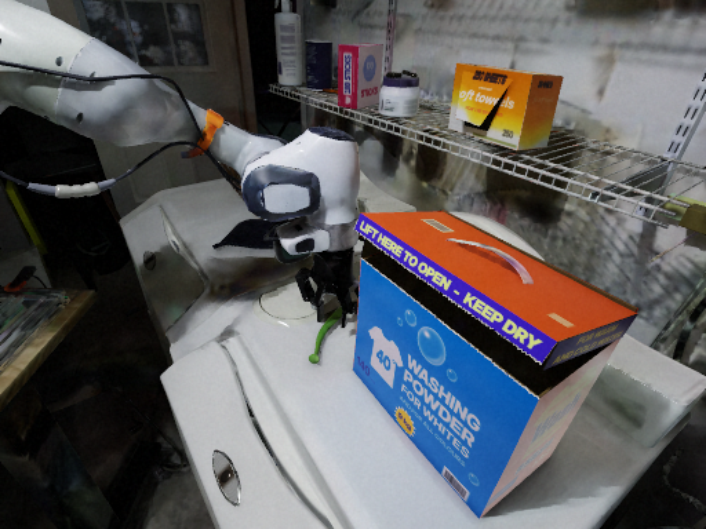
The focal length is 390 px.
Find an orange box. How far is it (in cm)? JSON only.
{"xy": [508, 115], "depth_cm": 72.6}
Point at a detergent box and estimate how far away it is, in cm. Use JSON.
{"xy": [457, 351], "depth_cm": 43.6}
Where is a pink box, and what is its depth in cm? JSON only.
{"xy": [359, 62], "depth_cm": 96.6}
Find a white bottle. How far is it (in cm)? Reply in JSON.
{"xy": [287, 25], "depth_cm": 119.3}
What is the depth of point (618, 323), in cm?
38.6
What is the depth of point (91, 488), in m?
1.022
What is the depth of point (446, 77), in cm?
114.1
